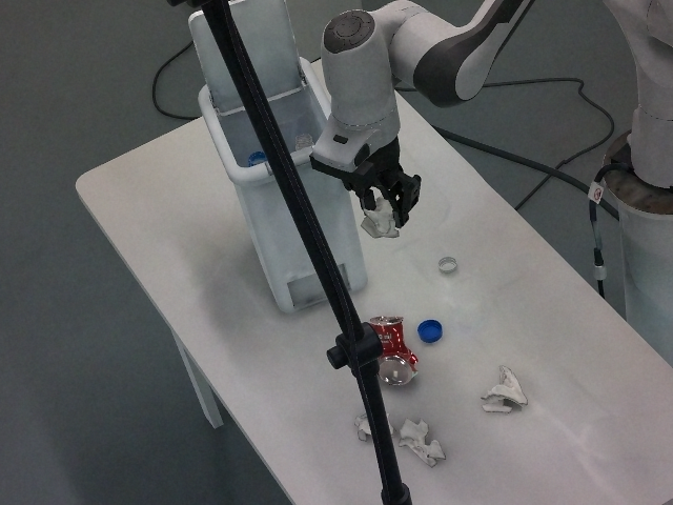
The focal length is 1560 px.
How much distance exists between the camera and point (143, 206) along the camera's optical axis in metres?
2.831

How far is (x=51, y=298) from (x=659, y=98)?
178.6cm

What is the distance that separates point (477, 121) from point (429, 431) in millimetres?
1704

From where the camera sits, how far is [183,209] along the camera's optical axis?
280.8 centimetres

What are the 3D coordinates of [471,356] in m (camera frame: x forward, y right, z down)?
(2.465, 0.213, 0.164)

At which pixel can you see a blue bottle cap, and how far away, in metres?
[431, 328], 2.515 metres

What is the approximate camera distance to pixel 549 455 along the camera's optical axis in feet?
7.581

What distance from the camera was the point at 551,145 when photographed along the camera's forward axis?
3850 millimetres

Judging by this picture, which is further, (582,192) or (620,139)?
(582,192)

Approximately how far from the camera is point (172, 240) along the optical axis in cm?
275.8

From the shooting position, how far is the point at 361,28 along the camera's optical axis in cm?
198.7

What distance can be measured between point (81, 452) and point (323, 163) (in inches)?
60.85

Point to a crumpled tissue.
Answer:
(372, 221)

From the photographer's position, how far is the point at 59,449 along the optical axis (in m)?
3.449

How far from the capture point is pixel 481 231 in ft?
8.683

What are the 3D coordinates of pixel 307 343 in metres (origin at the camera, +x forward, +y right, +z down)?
(2.540, -0.047, 0.148)

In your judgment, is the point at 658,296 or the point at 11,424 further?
the point at 11,424

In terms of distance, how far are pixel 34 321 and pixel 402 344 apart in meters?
1.513

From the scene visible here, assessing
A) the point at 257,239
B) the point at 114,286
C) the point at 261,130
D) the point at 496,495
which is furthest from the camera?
the point at 114,286
